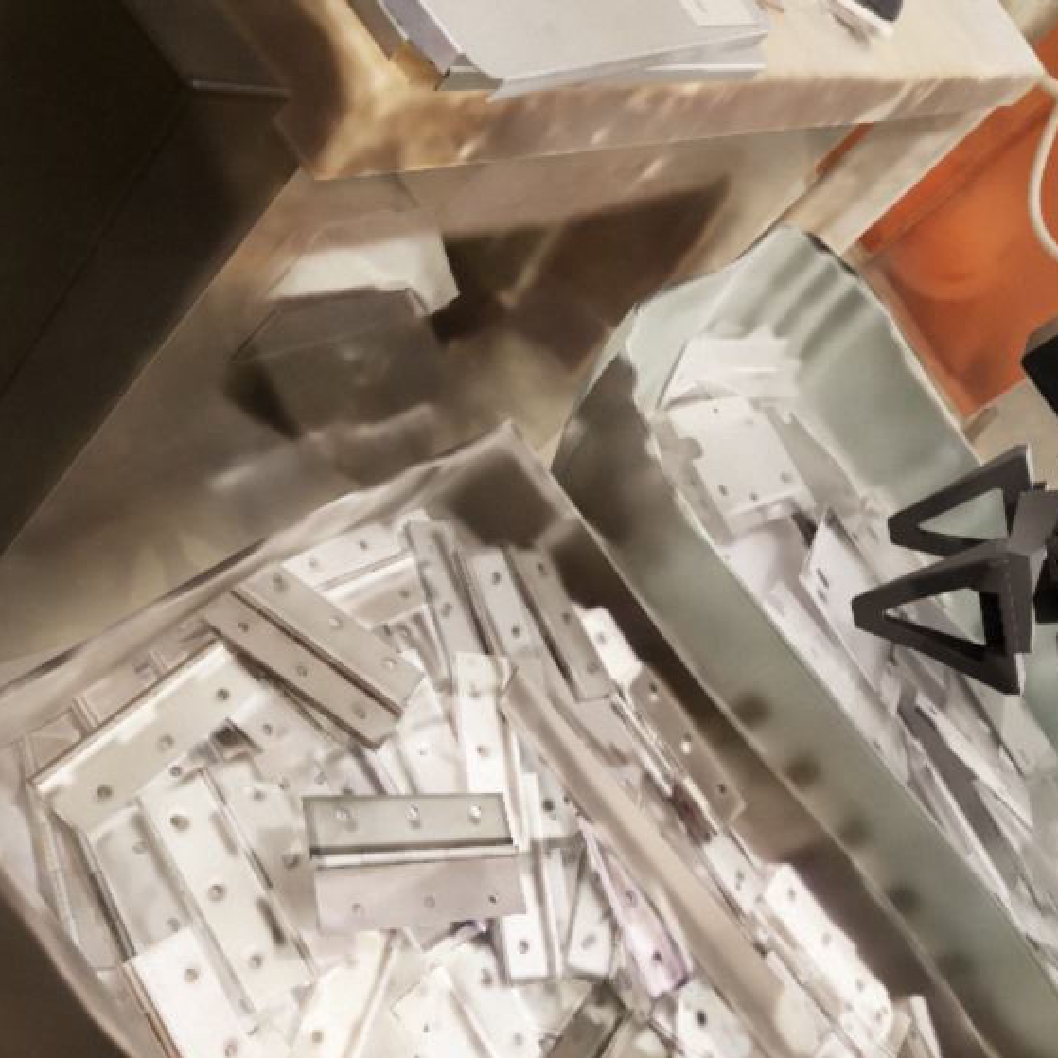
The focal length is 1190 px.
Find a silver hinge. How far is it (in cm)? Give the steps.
Position in the image: (352, 865)
Edge pixels: (407, 793), (422, 925)
Size in the image = sqrt((422 - 407)^2 + (925 - 793)^2) = 133 px
Actual size: about 4.0 cm
Distance from the camera = focal length * actual size / size in the image = 1190 * 4.0 / 133 = 35.8 cm
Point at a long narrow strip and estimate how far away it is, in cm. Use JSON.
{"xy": [678, 886], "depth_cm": 42.3}
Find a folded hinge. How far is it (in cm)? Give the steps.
Position in the image: (118, 769)
Edge pixels: (53, 810), (234, 657)
Size in the image = sqrt((234 - 53)^2 + (810 - 657)^2) = 237 px
Actual size: about 7.0 cm
Distance from the camera = focal length * actual size / size in the image = 1190 * 7.0 / 237 = 35.1 cm
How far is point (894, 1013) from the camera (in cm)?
49.0
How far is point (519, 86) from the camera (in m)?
0.382
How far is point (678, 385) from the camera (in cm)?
63.5
